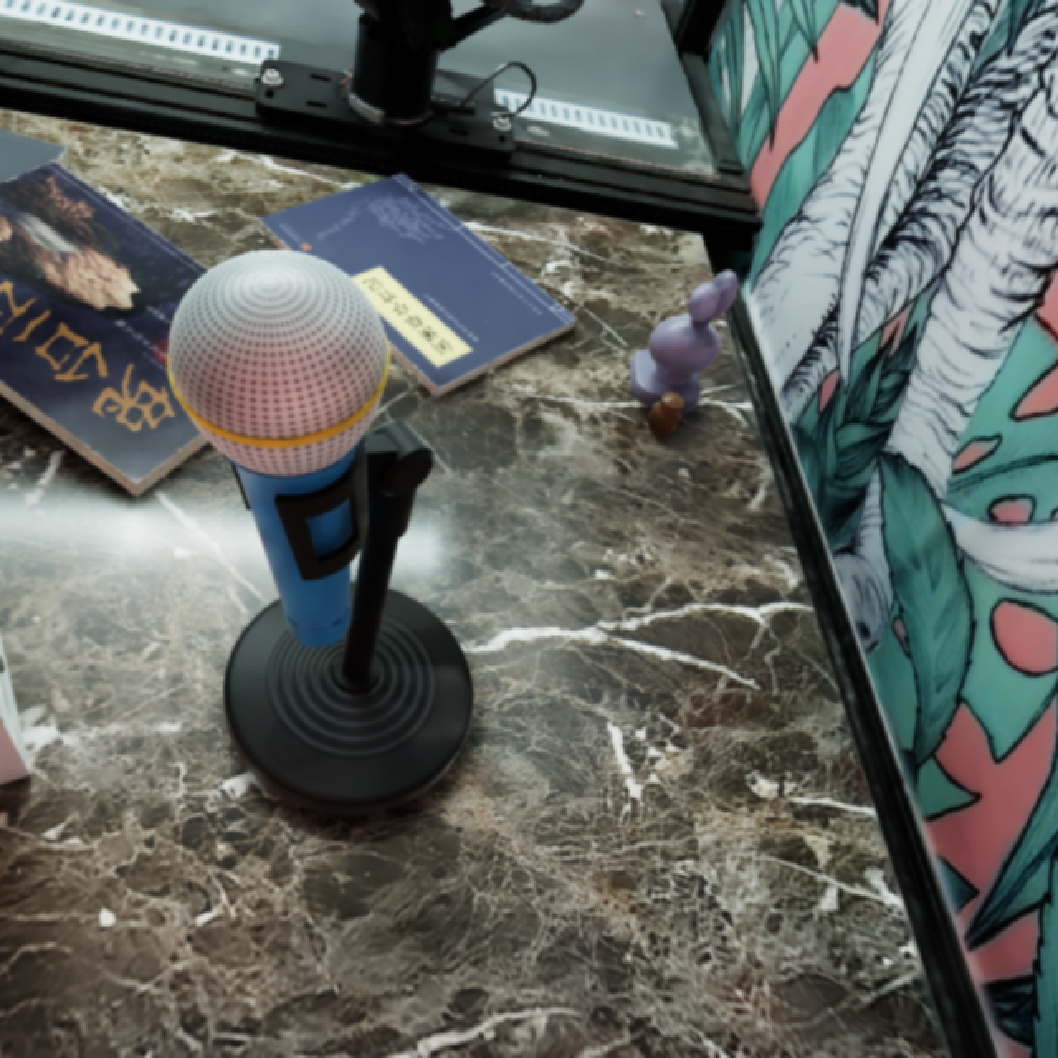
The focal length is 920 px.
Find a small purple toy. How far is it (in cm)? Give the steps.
Location: (670, 354)
Edge pixels: (657, 325), (718, 351)
Apparent size = sqrt((718 - 657)^2 + (351 - 325)^2) = 66 px
Physical size ≈ 4.2 cm
Distance from the camera = focal length * physical size / apparent size = 920 * 4.2 / 66 = 58.5 cm
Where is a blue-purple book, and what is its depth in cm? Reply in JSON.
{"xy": [432, 275], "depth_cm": 62.2}
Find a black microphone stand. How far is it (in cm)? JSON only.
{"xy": [415, 698], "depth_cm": 41.7}
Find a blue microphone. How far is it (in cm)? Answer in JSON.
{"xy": [263, 341], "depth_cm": 19.8}
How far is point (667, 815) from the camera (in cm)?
43.3
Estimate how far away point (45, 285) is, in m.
0.517
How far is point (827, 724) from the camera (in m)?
0.486
